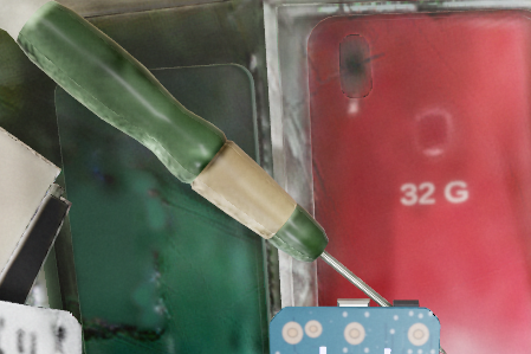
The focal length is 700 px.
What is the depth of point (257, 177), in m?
0.152
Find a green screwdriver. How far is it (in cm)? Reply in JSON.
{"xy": [176, 127], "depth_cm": 14.7}
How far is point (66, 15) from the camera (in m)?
0.141
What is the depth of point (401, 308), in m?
0.162
